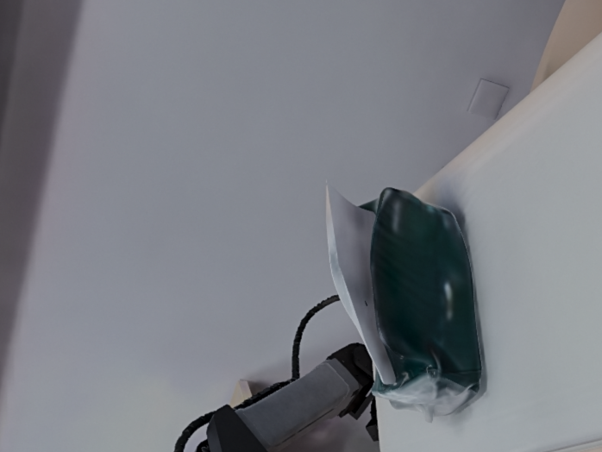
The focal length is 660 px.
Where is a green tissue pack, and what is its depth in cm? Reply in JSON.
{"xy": [396, 291], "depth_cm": 49.1}
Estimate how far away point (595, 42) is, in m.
0.452
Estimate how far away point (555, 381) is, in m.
0.435
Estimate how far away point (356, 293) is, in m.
0.497
